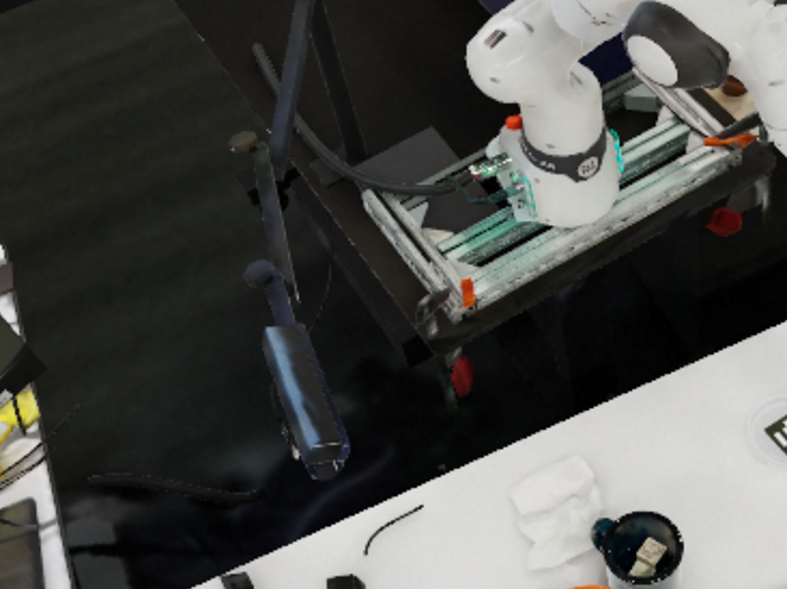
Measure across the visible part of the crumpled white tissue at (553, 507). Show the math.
True size: about 13.0 cm
Edges: (536, 472), (577, 554)
Apparent size = sqrt((577 - 536)^2 + (554 - 472)^2) = 92 px
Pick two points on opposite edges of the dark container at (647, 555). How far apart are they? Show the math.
True size: about 10.4 cm
Edges: (608, 571), (683, 541)
Apparent size = sqrt((683 - 608)^2 + (571 - 541)^2) = 81 px
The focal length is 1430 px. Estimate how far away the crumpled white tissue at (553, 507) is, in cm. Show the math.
Distance from the camera = focal length * true size / apparent size = 1430 * 13.0 / 92 = 202.1 cm
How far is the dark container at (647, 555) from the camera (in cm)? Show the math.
Distance from the camera = focal length * true size / apparent size = 1430 * 10.4 / 81 = 183.6 cm
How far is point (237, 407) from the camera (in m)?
3.100
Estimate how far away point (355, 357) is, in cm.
313.6
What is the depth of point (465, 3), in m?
2.444
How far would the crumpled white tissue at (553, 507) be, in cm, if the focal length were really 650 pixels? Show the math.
Distance from the camera = focal length * true size / apparent size = 650 * 13.0 / 92 = 91.8 cm
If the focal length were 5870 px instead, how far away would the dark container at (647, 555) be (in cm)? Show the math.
Distance from the camera = focal length * true size / apparent size = 5870 * 10.4 / 81 = 753.7 cm
